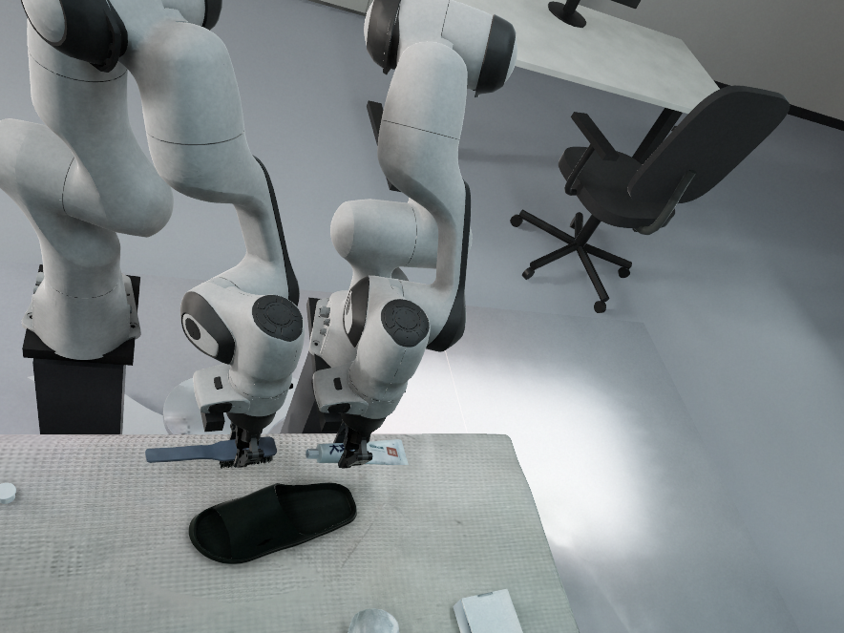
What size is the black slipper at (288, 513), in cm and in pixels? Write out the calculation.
True size ≈ 27.6 cm
Edges: (194, 547), (350, 491)
Apparent size = √((350 − 194)² + (547 − 491)²) = 166 px
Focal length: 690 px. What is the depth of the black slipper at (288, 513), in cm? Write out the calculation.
Distance = focal length × true size ÷ apparent size = 690 × 27.6 ÷ 166 = 114.7 cm
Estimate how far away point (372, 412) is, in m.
1.015
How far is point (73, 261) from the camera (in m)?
1.055
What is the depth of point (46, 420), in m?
1.318
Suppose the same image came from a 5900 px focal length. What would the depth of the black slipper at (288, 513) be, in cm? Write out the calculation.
Distance = focal length × true size ÷ apparent size = 5900 × 27.6 ÷ 166 = 981.0 cm
